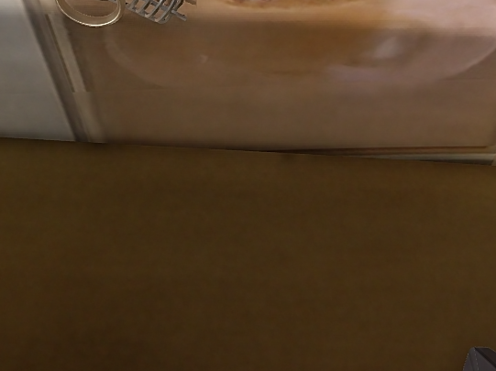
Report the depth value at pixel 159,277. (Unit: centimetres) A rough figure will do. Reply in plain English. The picture puts pixel 159,277 at a depth of 15 cm.
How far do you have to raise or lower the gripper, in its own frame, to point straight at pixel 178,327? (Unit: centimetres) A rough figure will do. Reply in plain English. The gripper's vertical error to pixel 178,327, expressed in its own frame, is 2 cm down.
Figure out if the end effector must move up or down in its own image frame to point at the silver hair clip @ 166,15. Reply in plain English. Pointing the TCP at the silver hair clip @ 166,15 means moving it in the image up.
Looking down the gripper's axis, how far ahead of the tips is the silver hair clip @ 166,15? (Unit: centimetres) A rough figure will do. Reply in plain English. Along the gripper's pointing direction, the silver hair clip @ 166,15 lies ahead of the fingertips by 4 cm.
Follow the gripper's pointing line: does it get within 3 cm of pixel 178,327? Yep.
